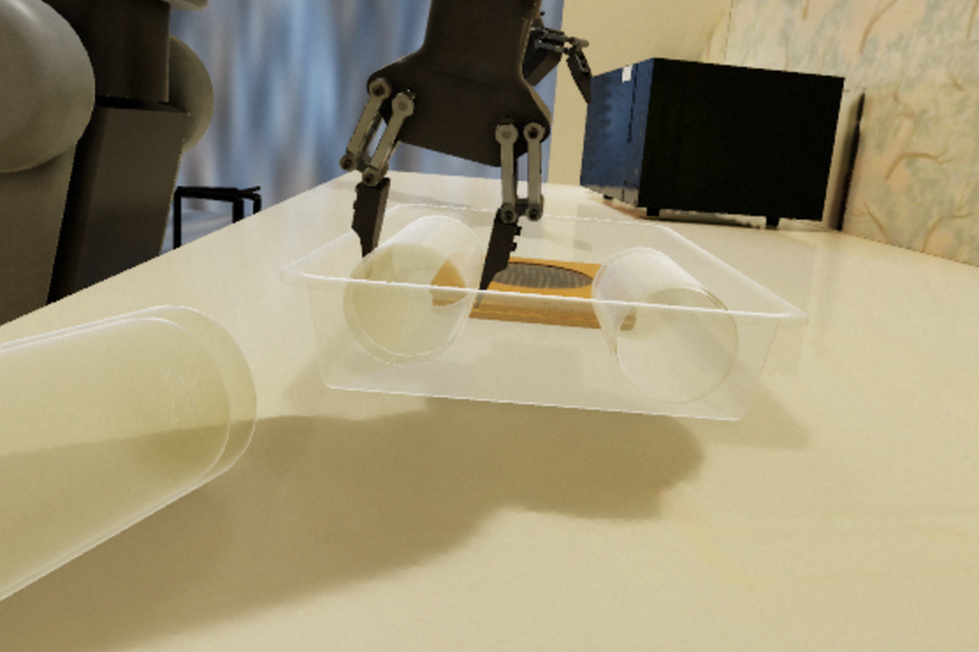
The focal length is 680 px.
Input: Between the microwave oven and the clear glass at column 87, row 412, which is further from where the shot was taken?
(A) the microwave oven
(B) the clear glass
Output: A
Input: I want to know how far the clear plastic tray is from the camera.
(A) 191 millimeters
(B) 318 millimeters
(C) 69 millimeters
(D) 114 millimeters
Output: B
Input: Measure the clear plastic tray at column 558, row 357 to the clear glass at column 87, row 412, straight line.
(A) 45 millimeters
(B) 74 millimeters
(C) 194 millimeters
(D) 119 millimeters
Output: C
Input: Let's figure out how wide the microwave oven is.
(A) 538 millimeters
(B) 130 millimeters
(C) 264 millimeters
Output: C
